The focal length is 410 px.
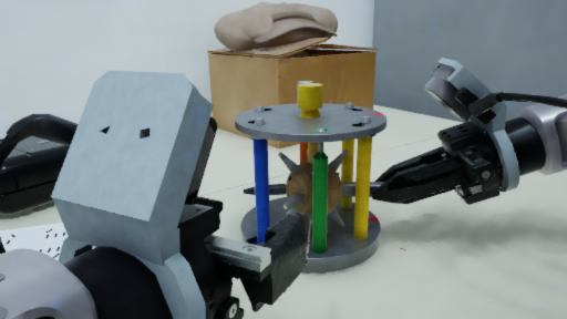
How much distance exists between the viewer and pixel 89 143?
158 millimetres

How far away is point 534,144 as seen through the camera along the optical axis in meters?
0.333

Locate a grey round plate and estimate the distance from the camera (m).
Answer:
(301, 129), 0.324 m

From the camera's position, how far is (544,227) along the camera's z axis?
0.415 meters

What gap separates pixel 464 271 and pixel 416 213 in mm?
114

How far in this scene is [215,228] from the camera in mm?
179

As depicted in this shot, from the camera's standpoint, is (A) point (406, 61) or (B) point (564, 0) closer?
(B) point (564, 0)

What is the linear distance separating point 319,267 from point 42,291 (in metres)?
0.255

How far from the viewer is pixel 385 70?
1.103 m

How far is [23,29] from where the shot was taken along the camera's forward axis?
2.291ft

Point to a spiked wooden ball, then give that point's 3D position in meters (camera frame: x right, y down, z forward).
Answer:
[306, 168], at (0.020, 0.008, 0.364)

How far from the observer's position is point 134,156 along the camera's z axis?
14.7cm

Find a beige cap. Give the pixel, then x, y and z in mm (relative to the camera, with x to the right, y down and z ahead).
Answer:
[287,23], at (7, -235, 716)

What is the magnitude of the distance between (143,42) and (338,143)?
0.433 metres

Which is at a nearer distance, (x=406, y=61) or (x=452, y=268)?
(x=452, y=268)

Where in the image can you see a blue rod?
(263,209)

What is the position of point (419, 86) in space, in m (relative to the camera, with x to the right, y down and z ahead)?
(0.336, -0.180, 1.025)

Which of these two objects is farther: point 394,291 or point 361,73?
point 361,73

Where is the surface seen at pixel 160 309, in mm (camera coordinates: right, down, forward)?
(-43, 53, 145)

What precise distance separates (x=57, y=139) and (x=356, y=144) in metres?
0.589

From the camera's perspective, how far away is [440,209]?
0.459 metres
